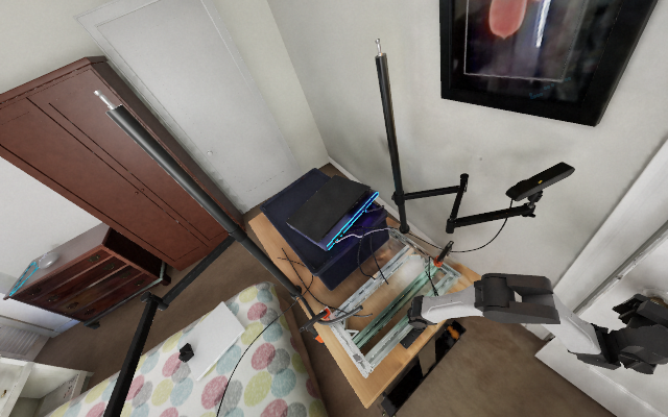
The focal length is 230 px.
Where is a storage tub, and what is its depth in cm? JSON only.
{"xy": [347, 264], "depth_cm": 94.6}
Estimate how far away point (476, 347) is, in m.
1.33
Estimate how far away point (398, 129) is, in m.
1.38
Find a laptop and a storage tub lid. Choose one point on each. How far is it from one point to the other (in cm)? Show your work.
Laptop: pixel (340, 211), depth ≈ 98.2 cm
Storage tub lid: pixel (308, 187), depth ≈ 124.7 cm
Gap in the image plane ≈ 21.3 cm
Depth gap = 124.7 − 98.2 = 26.5 cm
Distance = √(gap in the image plane² + depth gap²) = √(21.3² + 26.5²) = 34.0 cm
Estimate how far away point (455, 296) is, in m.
0.60
